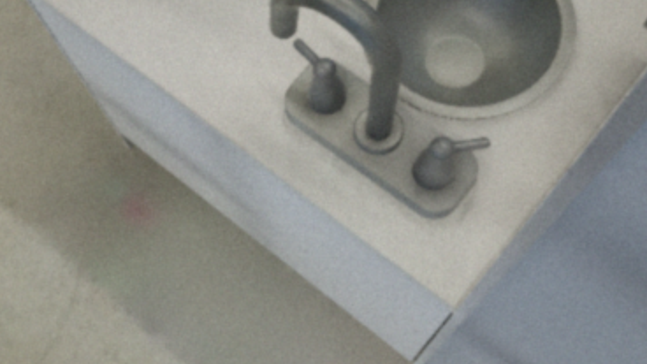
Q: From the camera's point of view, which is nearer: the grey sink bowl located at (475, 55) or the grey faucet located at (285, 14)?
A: the grey faucet
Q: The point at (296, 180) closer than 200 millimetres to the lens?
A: no
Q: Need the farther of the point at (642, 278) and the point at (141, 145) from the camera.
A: the point at (141, 145)
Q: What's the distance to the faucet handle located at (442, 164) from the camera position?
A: around 542 millimetres
